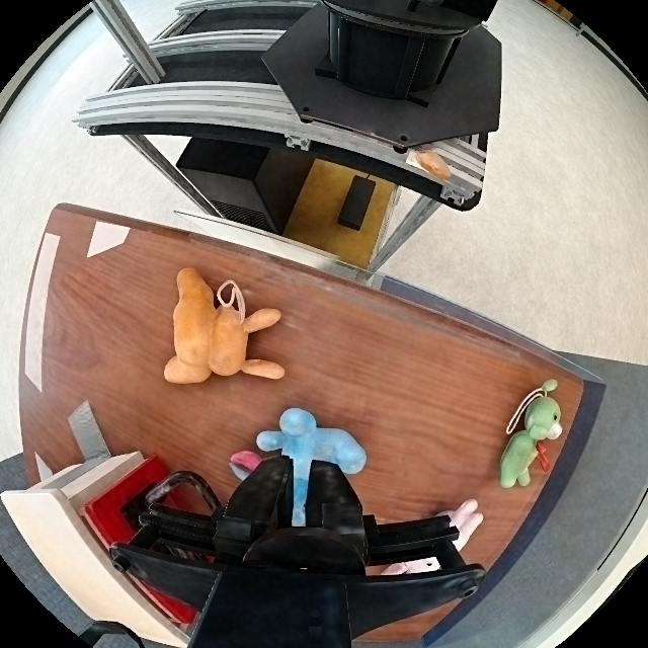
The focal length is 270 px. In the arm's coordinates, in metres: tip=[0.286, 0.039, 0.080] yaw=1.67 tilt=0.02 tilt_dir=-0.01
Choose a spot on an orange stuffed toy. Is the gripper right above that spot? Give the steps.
Orange stuffed toy: pixel (222, 337)
Where the gripper would land: (308, 438)
Gap right in the picture ≈ -0.049 m
Gap up in the picture ≈ 0.058 m
Picture right, in the arm's axes = (cos(yaw), sin(yaw)) = (cos(1.67), sin(1.67)) = (-0.099, 0.995)
Picture up, in the arm's axes = (-sin(yaw), cos(yaw)) = (-0.995, -0.099)
Move = gap right × picture right + gap up × picture up = -0.049 × (-0.099, 0.995) + 0.058 × (-0.995, -0.099) = (-0.053, -0.054) m
Target = tip + move = (0.286, 0.039) + (-0.053, -0.054) = (0.233, -0.015) m
Distance to move = √((-0.053)² + (-0.054)²) = 0.076 m
Lined up (within 0.02 m)? 0.076 ≥ 0.02, so no
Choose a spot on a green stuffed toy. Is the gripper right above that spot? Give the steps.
Green stuffed toy: pixel (524, 452)
Where the gripper would land: (308, 438)
Gap right in the picture ≈ 0.159 m
Gap up in the picture ≈ -0.030 m
Picture right, in the arm's axes = (cos(yaw), sin(yaw)) = (cos(1.67), sin(1.67)) = (-0.099, 0.995)
Picture up, in the arm's axes = (-sin(yaw), cos(yaw)) = (-0.995, -0.099)
Move = gap right × picture right + gap up × picture up = 0.159 × (-0.099, 0.995) + (-0.030) × (-0.995, -0.099) = (0.014, 0.161) m
Target = tip + move = (0.286, 0.039) + (0.014, 0.161) = (0.300, 0.200) m
Distance to move = √(0.014² + 0.161²) = 0.162 m
Lined up (within 0.02 m)? 0.162 ≥ 0.02, so no
